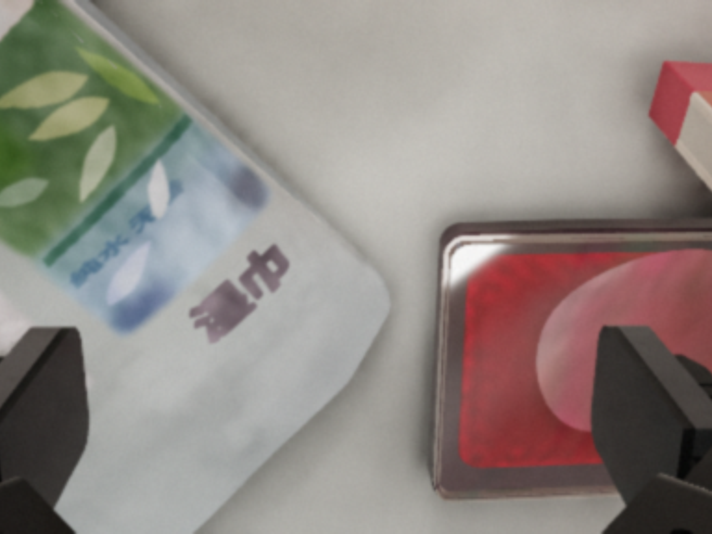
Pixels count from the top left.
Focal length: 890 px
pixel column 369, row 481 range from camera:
10.7 in
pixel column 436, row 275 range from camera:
10.0 in
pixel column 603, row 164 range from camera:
9.7 in
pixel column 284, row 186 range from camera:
9.3 in
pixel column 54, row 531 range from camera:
3.2 in
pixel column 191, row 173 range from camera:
8.0 in
